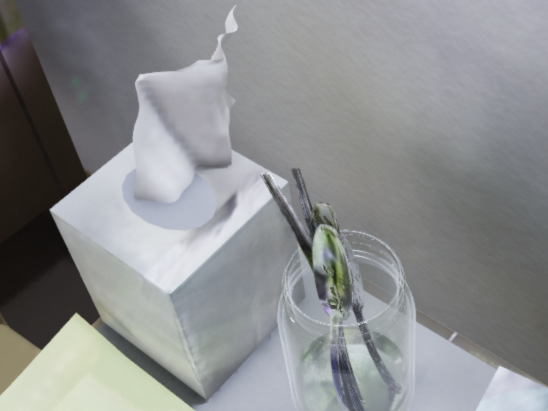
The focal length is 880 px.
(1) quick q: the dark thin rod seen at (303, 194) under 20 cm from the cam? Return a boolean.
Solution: False
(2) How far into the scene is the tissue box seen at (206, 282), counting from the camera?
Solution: 53.4 cm
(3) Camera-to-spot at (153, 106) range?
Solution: 53.6 cm
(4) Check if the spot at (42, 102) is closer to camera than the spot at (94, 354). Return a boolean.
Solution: False
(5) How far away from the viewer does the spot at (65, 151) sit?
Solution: 137.5 cm
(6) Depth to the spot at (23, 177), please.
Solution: 136.3 cm
